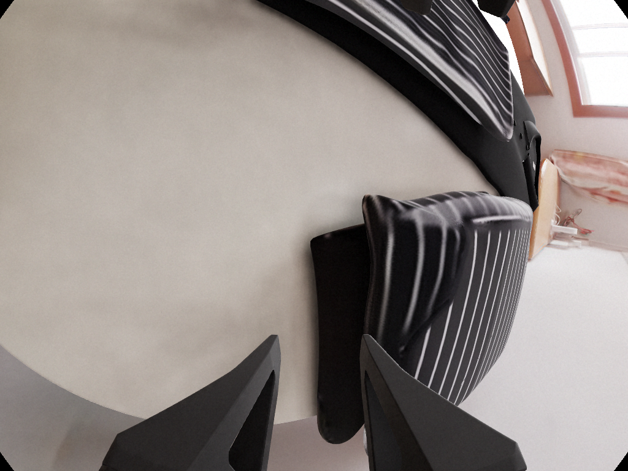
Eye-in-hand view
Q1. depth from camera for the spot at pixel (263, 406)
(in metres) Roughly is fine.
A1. About 0.08 metres

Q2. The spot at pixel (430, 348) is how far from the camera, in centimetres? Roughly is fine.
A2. About 12 centimetres

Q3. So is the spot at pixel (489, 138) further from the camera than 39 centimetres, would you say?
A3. No

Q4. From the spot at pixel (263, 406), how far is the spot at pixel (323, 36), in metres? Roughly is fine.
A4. About 0.19 metres

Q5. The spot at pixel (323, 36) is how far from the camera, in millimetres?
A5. About 126 millimetres

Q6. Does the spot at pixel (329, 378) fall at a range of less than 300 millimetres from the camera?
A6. Yes

